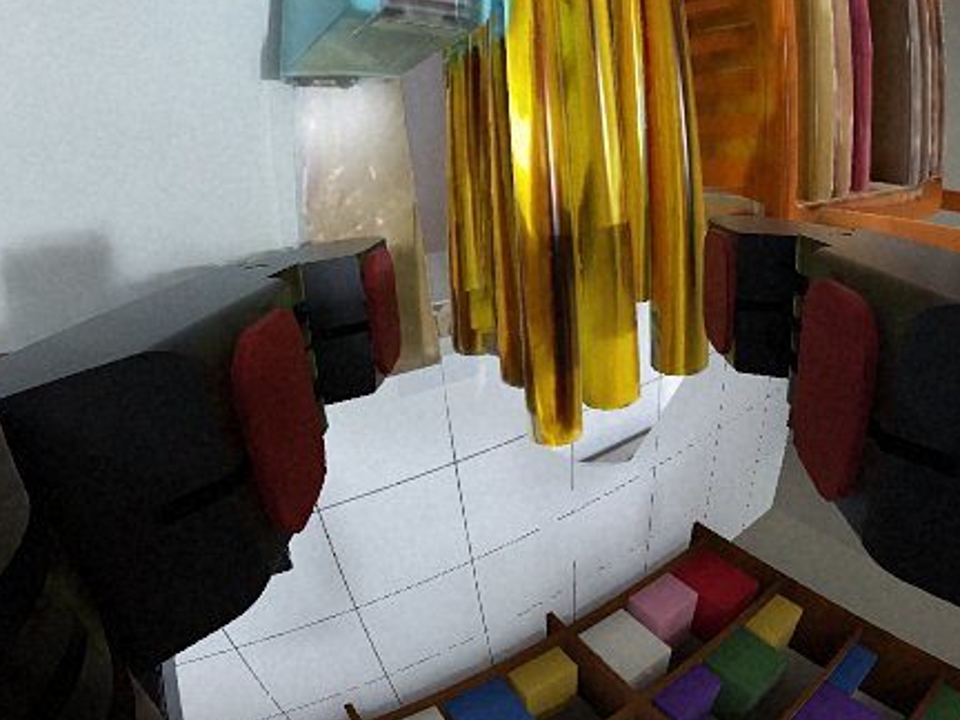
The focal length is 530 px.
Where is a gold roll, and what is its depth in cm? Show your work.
Location: (530, 181)
Opposite edges: (508, 88), (562, 85)
Size in pixels = √((562 − 508)² + (88 − 85)²) = 54 px
Actual size ≈ 1.7 cm
Distance = focal length × actual size ÷ size in pixels = 530 × 1.7 ÷ 54 = 16.7 cm
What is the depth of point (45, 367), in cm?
4.2
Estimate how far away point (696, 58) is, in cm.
26.1
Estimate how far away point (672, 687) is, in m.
1.427
